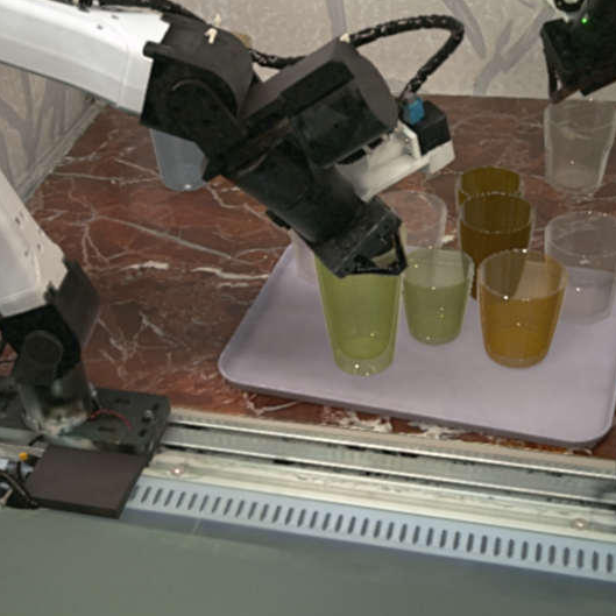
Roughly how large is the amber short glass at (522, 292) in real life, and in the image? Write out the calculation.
True size ≈ 11.4 cm
Opposite edges: (522, 249), (522, 367)
Size in pixels = 367 - 249 = 118 px
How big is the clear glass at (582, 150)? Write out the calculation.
True size ≈ 11.4 cm
Opposite edges: (582, 97), (582, 193)
Size in pixels = 193 - 97 = 96 px
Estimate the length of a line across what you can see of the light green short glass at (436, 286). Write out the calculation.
True size ≈ 9.9 cm
Opposite edges: (428, 344), (442, 246)
Size in pixels = √((442 - 428)² + (344 - 246)²) = 99 px
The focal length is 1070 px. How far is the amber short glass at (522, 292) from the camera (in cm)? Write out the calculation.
Distance = focal length × true size / size in pixels = 1070 × 11.4 / 118 = 103.4 cm
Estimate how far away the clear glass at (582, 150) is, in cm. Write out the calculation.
Distance = focal length × true size / size in pixels = 1070 × 11.4 / 96 = 127.1 cm
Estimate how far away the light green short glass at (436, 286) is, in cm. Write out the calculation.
Distance = focal length × true size / size in pixels = 1070 × 9.9 / 99 = 107.0 cm
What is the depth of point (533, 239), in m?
1.213
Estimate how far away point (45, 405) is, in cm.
96.3
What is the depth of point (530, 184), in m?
1.304
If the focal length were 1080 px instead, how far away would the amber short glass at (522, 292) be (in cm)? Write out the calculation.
Distance = focal length × true size / size in pixels = 1080 × 11.4 / 118 = 104.3 cm
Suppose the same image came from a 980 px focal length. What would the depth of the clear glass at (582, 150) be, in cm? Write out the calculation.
Distance = focal length × true size / size in pixels = 980 × 11.4 / 96 = 116.4 cm
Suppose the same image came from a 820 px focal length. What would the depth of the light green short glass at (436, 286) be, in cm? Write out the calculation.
Distance = focal length × true size / size in pixels = 820 × 9.9 / 99 = 82.0 cm
